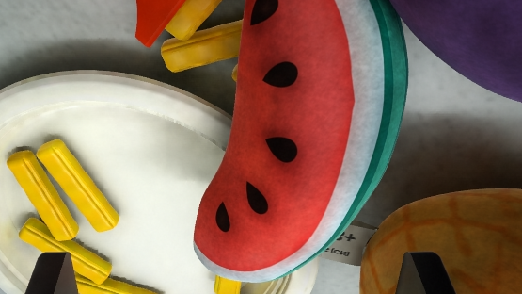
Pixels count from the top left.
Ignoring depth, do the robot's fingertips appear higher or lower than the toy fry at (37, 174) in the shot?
lower

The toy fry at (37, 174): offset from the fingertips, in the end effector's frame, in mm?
90 mm to the left, 58 mm down and 110 mm forward

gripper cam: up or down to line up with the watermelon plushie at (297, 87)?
up

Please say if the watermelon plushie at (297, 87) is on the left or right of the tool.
right

